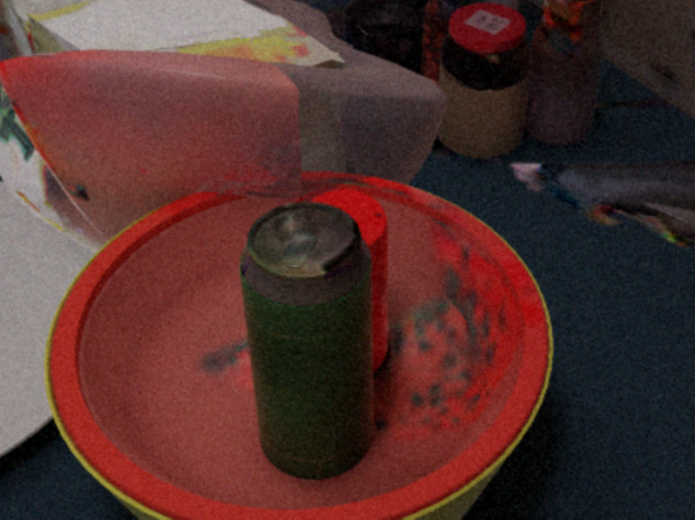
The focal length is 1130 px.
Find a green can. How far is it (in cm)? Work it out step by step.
Pixel: (316, 406)
Opposite edges: (247, 343), (372, 337)
Size in the image = sqrt((372 - 247)^2 + (343 - 337)^2) = 125 px
True size ≈ 5.2 cm
Distance = focal length * true size / size in the image = 1130 * 5.2 / 125 = 47.0 cm
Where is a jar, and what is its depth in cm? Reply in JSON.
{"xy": [488, 91], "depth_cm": 73.6}
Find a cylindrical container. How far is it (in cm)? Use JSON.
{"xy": [561, 48], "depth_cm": 73.4}
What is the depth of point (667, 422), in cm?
60.5
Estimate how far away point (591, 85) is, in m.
0.76
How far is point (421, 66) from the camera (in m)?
0.83
